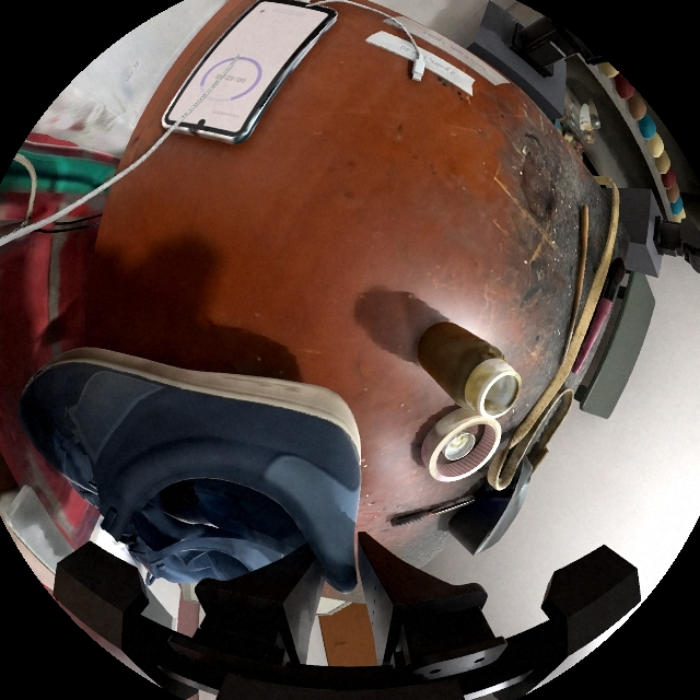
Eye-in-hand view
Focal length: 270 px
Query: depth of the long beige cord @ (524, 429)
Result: 0.286 m.
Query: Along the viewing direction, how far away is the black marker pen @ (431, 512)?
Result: 0.312 m.
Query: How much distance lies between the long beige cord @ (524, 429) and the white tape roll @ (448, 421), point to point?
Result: 0.137 m.
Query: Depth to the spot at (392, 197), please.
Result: 0.176 m.
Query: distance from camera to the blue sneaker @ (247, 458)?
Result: 0.100 m.
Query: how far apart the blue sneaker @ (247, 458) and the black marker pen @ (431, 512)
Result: 0.319 m.
